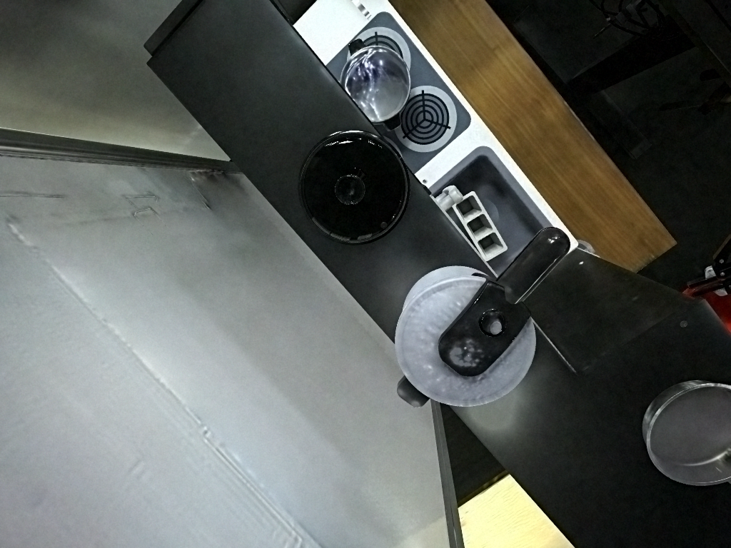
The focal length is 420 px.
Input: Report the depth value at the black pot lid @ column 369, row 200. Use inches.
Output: 17 inches.
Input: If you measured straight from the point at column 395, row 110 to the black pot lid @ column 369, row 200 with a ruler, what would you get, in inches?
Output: 16 inches.
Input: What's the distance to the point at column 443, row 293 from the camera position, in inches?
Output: 15 inches.
